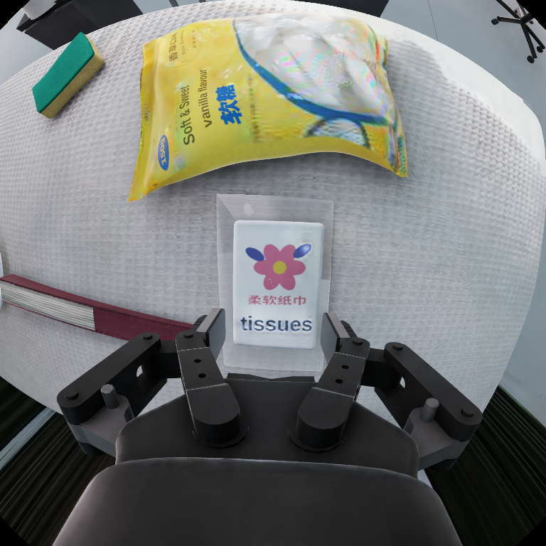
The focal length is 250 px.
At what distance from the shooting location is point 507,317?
0.223m

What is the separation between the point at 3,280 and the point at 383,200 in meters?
0.463

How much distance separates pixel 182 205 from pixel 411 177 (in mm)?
206

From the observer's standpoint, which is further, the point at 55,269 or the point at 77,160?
the point at 55,269

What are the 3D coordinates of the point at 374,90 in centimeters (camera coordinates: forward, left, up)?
(14.9, -7.9, 14.2)

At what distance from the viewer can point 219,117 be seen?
142 millimetres

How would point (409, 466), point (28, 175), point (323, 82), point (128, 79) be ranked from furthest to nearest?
1. point (28, 175)
2. point (128, 79)
3. point (323, 82)
4. point (409, 466)

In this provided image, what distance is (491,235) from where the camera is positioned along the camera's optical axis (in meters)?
0.202

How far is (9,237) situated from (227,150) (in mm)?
350

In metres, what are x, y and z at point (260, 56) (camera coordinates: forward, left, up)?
(0.129, 0.009, 0.150)

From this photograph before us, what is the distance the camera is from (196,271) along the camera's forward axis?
217 mm

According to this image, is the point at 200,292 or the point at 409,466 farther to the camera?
the point at 200,292

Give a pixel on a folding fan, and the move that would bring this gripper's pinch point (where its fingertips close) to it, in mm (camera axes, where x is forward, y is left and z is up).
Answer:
[112,320], offset (69, 165, -16)

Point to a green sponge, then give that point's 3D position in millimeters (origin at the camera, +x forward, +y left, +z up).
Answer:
(82, 67), at (148, 204, 220)

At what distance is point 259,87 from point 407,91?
0.506ft

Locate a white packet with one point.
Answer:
(291, 259)

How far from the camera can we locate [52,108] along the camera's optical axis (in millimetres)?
165

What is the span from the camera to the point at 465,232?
0.667ft

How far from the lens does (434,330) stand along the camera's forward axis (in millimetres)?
225

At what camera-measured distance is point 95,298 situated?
0.748 ft
